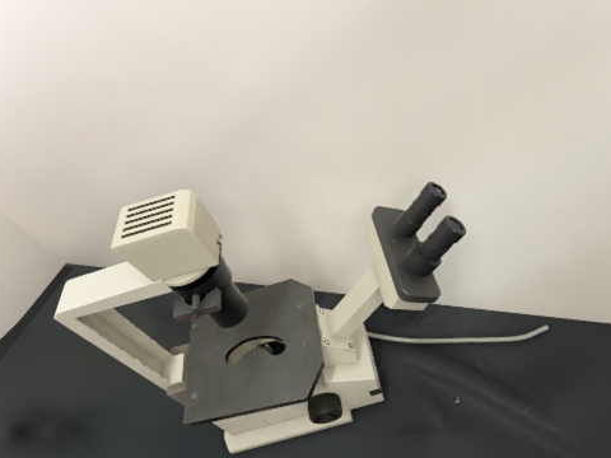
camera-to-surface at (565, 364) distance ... 0.59 m
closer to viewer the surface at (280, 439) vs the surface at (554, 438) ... the surface at (554, 438)
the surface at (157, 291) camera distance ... 0.42 m
